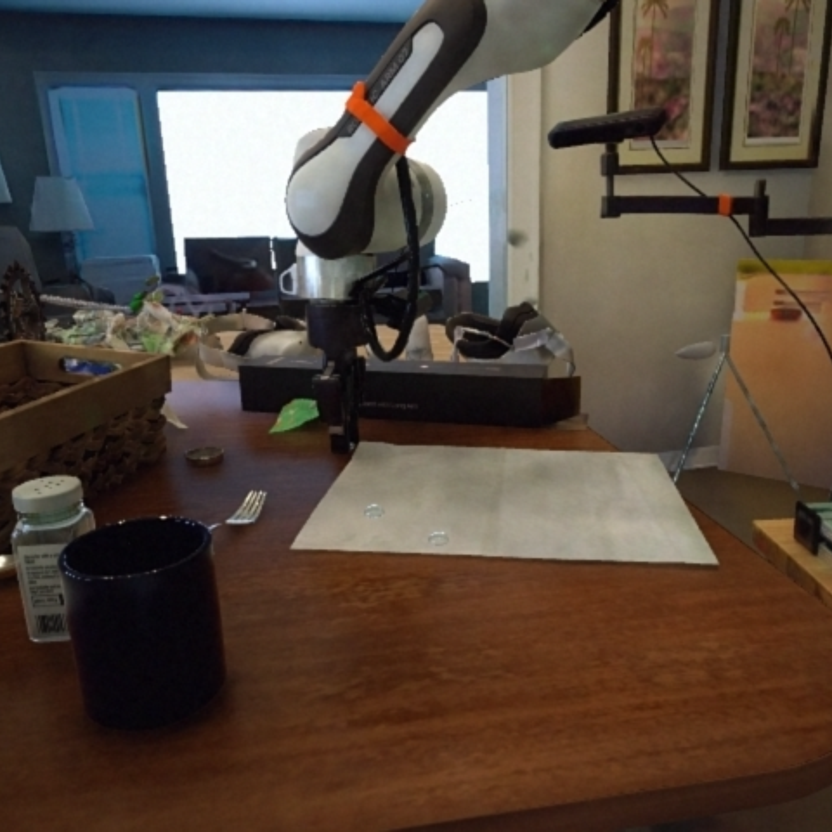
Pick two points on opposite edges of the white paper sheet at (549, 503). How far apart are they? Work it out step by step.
Actual size ≈ 35.0 cm
Edges: (326, 495), (687, 509)
Size in the image = sqrt((687 - 326)^2 + (509 - 495)^2) = 361 px
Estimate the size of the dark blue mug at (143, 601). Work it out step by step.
Actual size ≈ 12.1 cm
Edges: (129, 520), (165, 726)
Size in the image = sqrt((165 - 129)^2 + (726 - 520)^2) = 209 px
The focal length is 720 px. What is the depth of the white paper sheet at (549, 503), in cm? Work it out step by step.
Distance from the camera = focal length * actual size / size in the image = 720 * 35.0 / 361 = 69.8 cm
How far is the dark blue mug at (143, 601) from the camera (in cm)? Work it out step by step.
Distance from the camera = focal length * actual size / size in the image = 720 * 12.1 / 209 = 41.7 cm
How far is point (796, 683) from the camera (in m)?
0.430
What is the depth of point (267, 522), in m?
0.668
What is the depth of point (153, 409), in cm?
82.2
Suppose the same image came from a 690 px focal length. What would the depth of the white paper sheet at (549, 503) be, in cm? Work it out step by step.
Distance from the camera = focal length * actual size / size in the image = 690 * 35.0 / 361 = 66.9 cm
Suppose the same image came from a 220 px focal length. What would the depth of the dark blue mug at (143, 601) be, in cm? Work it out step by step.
Distance from the camera = focal length * actual size / size in the image = 220 * 12.1 / 209 = 12.7 cm
